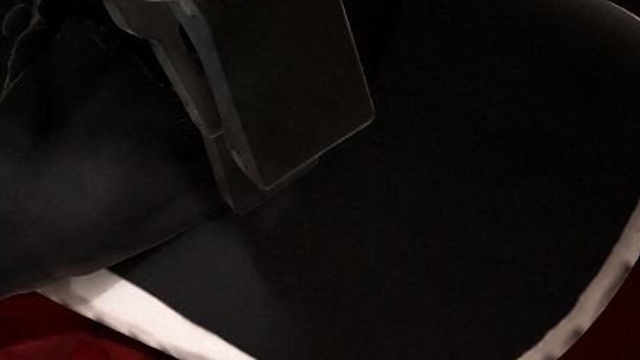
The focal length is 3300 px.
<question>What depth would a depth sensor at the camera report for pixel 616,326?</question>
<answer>82.2 cm</answer>
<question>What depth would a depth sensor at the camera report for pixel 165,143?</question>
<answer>72.1 cm</answer>
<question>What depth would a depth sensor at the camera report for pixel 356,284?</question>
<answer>72.8 cm</answer>
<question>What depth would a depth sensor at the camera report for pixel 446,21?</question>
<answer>73.3 cm</answer>
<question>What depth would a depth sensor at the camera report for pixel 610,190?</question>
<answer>72.2 cm</answer>
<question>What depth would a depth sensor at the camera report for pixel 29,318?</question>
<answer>76.6 cm</answer>
